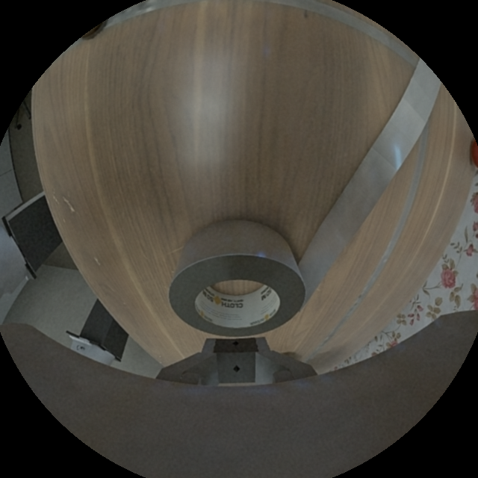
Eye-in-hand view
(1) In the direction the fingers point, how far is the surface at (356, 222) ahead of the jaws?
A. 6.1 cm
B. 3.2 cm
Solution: B
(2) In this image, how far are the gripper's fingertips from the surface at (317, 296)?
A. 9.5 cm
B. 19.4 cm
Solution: B
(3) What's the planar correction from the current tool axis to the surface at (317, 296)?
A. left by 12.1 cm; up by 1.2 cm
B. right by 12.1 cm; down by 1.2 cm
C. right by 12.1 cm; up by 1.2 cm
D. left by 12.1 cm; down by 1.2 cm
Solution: B
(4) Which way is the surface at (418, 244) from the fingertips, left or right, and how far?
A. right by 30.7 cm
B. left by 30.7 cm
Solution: A
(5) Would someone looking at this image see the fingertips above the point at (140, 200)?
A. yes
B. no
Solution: B
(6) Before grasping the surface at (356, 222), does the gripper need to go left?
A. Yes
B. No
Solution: B
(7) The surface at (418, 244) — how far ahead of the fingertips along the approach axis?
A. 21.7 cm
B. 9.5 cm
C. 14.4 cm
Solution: B
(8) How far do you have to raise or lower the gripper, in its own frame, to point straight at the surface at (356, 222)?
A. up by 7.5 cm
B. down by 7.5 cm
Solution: A
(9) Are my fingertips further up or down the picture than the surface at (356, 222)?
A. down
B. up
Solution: A
